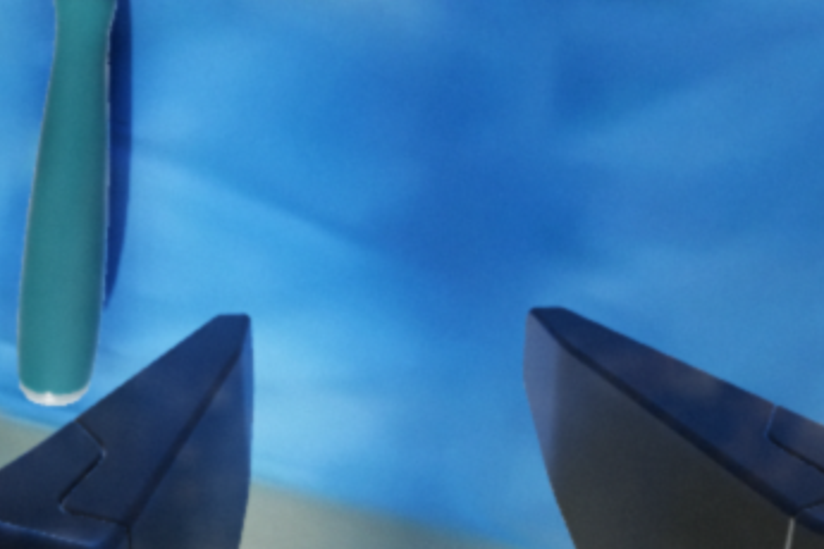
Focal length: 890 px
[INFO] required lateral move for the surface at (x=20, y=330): left
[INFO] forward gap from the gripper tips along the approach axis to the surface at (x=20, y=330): 0.06 meters
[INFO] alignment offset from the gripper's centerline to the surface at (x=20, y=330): left by 0.07 meters, then down by 0.03 meters
